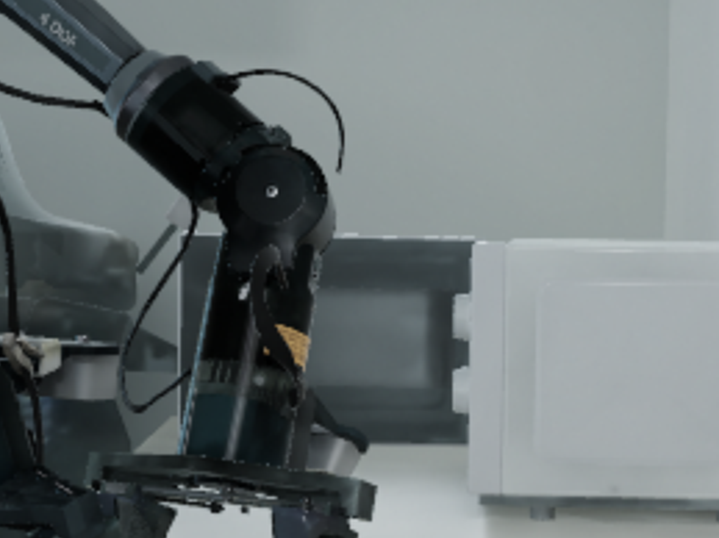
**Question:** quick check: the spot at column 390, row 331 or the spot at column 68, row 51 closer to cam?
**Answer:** The spot at column 68, row 51.

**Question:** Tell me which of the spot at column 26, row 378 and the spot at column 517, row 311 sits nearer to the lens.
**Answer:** The spot at column 26, row 378.

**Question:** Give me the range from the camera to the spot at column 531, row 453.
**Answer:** 2.05 m.

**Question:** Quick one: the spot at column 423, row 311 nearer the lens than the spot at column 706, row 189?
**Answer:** Yep.

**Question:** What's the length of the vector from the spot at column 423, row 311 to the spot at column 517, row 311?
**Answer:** 0.42 m.

